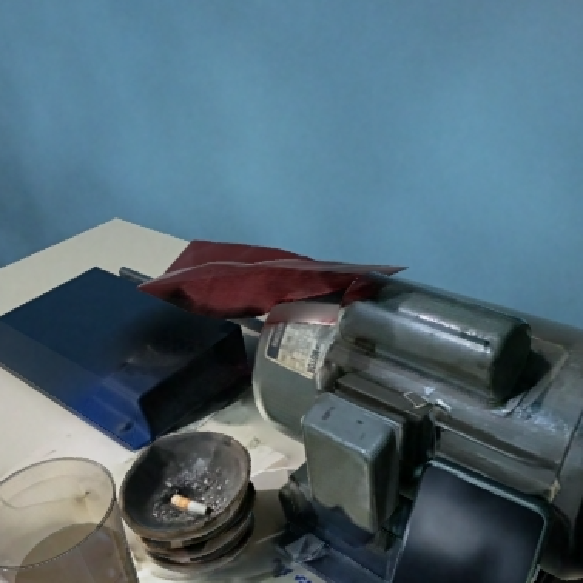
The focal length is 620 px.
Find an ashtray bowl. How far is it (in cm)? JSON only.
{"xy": [178, 463], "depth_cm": 52.4}
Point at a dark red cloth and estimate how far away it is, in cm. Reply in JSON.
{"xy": [238, 295], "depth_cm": 50.7}
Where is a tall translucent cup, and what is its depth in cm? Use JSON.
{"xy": [20, 523], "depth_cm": 41.2}
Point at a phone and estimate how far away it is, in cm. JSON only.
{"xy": [478, 537], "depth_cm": 36.6}
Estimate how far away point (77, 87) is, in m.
1.10
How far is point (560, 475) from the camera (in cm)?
34.7
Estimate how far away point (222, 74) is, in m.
0.87
